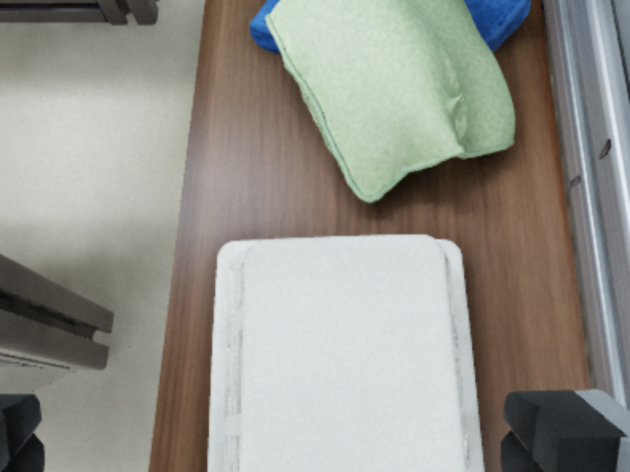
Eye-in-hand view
Please give the three-axis offset from the jaws to the green cloth @ (444,85). Measure in m. Digits only. Positive means left and down and forward.
=> -0.065, -0.070, 0.131
does the gripper need to shift right to line up with point (193,413)
Write 1 for yes and 0 for no.
=> 0
I need the approach-axis distance from the fingertips to point (193,413). Measure in m. Digits only.
=> 0.113
